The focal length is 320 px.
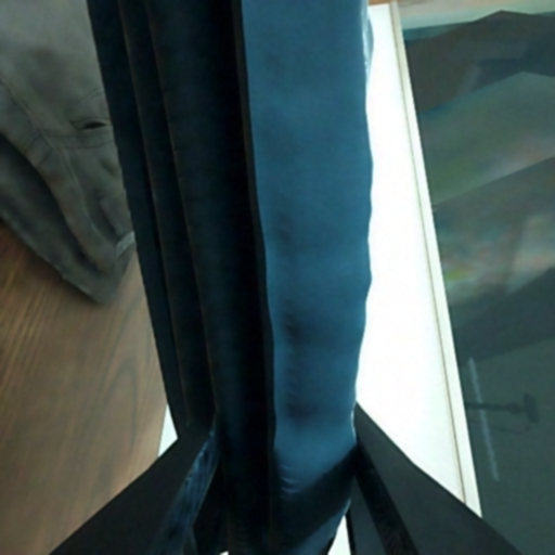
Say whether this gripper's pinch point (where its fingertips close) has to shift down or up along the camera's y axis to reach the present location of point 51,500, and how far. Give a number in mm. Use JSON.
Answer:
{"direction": "down", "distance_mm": 141}

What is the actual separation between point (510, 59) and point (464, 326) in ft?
1.891

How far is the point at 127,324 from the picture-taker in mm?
352

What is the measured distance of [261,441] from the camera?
0.238ft

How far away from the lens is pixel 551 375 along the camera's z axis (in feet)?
1.354

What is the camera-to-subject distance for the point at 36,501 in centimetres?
24.1

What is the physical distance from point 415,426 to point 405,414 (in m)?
0.016

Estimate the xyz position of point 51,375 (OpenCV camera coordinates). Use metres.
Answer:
(-0.183, 0.079, 0.255)

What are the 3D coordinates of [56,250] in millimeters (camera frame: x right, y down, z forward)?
(-177, -21, 253)

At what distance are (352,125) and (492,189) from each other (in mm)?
614

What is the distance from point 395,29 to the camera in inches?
26.19

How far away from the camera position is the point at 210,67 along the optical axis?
1.76 inches

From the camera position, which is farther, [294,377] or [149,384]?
[149,384]

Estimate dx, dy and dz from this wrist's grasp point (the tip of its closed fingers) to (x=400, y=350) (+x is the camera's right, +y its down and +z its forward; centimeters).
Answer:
(16.2, 5.8, 32.7)

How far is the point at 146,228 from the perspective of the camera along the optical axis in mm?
95

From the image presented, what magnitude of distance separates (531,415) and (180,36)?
531 mm

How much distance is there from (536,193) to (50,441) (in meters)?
0.710

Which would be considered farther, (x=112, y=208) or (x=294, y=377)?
(x=112, y=208)

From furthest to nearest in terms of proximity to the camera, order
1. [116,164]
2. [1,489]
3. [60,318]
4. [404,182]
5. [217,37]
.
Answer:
[404,182], [116,164], [60,318], [1,489], [217,37]

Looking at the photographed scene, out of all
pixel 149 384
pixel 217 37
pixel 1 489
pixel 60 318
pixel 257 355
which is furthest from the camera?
pixel 149 384

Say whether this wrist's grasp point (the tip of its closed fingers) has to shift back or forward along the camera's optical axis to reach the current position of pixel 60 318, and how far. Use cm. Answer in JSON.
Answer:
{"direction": "forward", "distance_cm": 17.0}

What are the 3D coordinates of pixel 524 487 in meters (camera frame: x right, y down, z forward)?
(0.291, 0.248, 0.373)

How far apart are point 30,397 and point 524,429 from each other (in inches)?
20.76

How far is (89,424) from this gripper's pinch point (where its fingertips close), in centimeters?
28.6

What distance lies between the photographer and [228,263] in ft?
0.181

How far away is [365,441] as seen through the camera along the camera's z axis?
65 mm

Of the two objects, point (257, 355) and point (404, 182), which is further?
point (404, 182)
